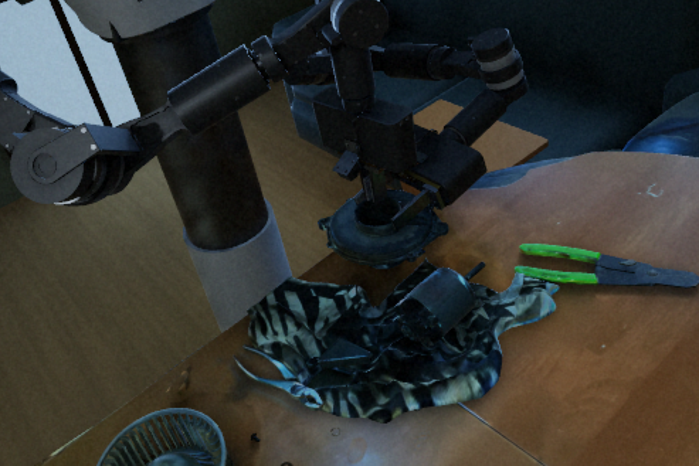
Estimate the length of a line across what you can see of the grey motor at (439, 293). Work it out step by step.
True size ≈ 6.5 cm
Edges: (426, 279), (462, 318)
Size in the image = √((462 − 426)² + (318 − 279)²) = 53 px
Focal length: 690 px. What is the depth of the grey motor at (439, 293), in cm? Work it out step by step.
Depth = focal length × true size ÷ size in the image = 690 × 6.5 ÷ 53 = 84.6 cm
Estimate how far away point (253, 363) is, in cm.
93.2
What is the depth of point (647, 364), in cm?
80.0
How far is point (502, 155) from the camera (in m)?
1.793
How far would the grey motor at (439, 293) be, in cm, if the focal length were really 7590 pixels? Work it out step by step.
Depth = focal length × true size ÷ size in the image = 7590 × 6.5 ÷ 53 = 930.8 cm
